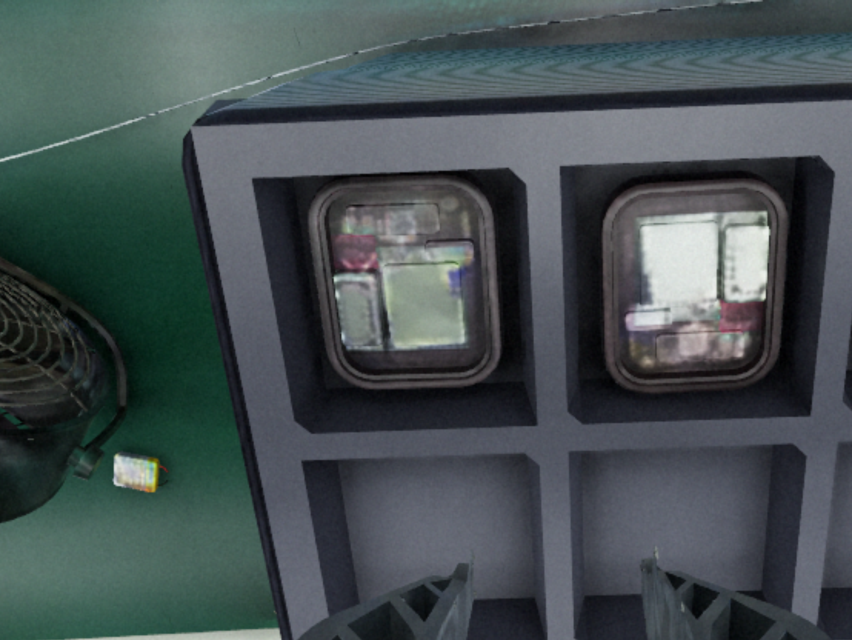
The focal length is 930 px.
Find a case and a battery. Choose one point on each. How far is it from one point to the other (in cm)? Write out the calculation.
Case: at (376, 242), depth ≈ 18.0 cm
Battery: at (143, 471), depth ≈ 41.3 cm
Gap in the image plane ≈ 15.5 cm
Depth gap = 41.3 - 18.0 = 23.3 cm
Distance = sqrt(gap in the image plane^2 + depth gap^2) = sqrt(15.5^2 + 23.3^2) = 28.0 cm
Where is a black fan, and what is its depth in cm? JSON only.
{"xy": [28, 468], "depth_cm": 31.6}
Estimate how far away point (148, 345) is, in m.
0.392
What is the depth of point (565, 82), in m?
0.179
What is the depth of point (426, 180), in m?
0.171
